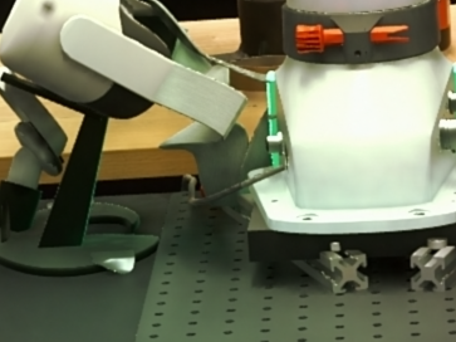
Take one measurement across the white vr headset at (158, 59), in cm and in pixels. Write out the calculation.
True size: about 9.0 cm
Edge pixels: (120, 119), (180, 25)
Size in the image = sqrt((180 - 120)^2 + (119 - 25)^2) = 112 px
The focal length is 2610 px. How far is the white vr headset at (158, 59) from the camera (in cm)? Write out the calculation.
Distance from the camera = focal length * true size / size in the image = 2610 * 9.0 / 112 = 209.7 cm
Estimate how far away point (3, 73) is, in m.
2.007
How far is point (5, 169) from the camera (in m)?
2.326
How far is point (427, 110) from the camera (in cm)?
189.8
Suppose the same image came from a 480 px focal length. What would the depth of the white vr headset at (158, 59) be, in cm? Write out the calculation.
Distance from the camera = focal length * true size / size in the image = 480 * 9.0 / 112 = 38.6 cm
